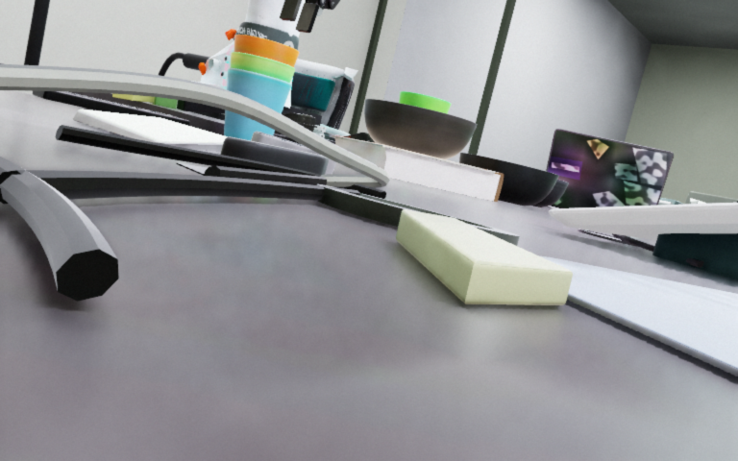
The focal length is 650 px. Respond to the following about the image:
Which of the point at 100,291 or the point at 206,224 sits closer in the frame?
the point at 100,291

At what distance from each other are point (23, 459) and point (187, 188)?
129mm

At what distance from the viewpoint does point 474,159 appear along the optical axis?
106.3 centimetres

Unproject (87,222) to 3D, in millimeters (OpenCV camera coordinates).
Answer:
(-34, -1, 79)

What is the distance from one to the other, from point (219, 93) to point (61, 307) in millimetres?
170

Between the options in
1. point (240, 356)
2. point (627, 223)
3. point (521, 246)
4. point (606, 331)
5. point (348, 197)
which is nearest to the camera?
point (240, 356)

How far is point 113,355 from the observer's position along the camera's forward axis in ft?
0.19

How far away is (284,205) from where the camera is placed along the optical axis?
0.707 ft

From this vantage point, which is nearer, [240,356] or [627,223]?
[240,356]

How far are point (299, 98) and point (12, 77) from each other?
127.9 cm

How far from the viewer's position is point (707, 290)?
0.25 meters

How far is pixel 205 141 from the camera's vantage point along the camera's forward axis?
0.38 metres

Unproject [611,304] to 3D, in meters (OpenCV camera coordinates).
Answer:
(0.055, 0.017, 0.145)

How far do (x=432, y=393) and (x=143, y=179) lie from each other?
0.10m

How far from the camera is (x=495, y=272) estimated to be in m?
0.12

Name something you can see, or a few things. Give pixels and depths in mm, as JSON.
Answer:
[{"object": "orange cup", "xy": [242, 42], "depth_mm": 754}, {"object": "green cup", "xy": [280, 69], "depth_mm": 761}, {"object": "pale yellow block", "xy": [466, 257], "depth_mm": 120}]

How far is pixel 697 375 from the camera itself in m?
0.11

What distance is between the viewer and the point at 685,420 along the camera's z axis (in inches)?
3.12
